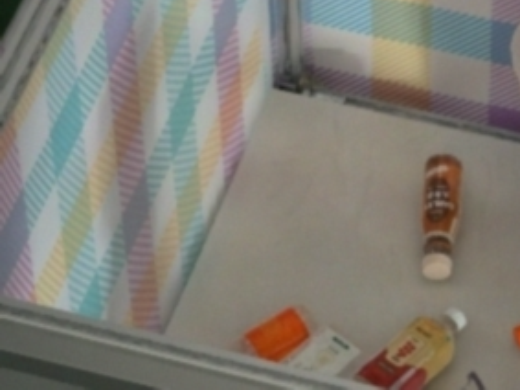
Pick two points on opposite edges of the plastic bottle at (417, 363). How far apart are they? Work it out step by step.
True size ≈ 7.1 cm
Edge pixels: (394, 338), (430, 378)
Size in the image = sqrt((430 - 394)^2 + (378 - 338)^2) = 54 px
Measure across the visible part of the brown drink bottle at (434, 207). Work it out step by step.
True size ≈ 5.5 cm
Edge pixels: (420, 207), (461, 209)
Size in the image = sqrt((461 - 420)^2 + (209 - 207)^2) = 41 px
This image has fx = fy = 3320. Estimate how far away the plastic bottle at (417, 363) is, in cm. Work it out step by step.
Depth = focal length * true size / size in the image = 3320 * 7.1 / 54 = 436.5 cm
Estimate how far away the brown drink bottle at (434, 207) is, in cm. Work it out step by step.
Depth = focal length * true size / size in the image = 3320 * 5.5 / 41 = 445.4 cm
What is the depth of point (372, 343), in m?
4.439
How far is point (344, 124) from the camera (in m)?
4.705
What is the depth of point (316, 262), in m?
4.532
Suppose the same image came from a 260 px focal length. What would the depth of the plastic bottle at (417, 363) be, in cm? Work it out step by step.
Depth = focal length * true size / size in the image = 260 * 7.1 / 54 = 34.2 cm
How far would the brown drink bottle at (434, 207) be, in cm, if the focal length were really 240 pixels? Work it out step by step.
Depth = focal length * true size / size in the image = 240 * 5.5 / 41 = 32.2 cm
